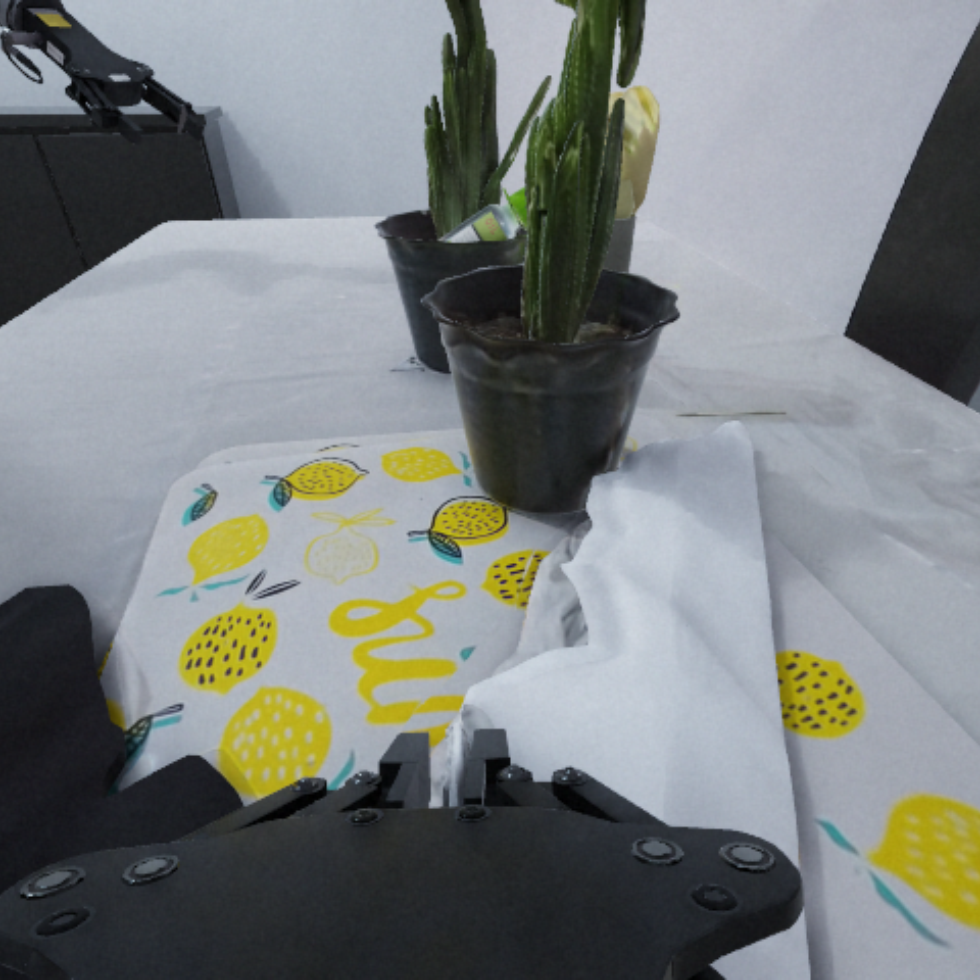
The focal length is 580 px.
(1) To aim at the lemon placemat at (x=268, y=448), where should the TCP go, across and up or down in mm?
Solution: Left 132 mm, up 112 mm
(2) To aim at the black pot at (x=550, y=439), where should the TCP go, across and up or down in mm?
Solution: Right 34 mm, up 99 mm
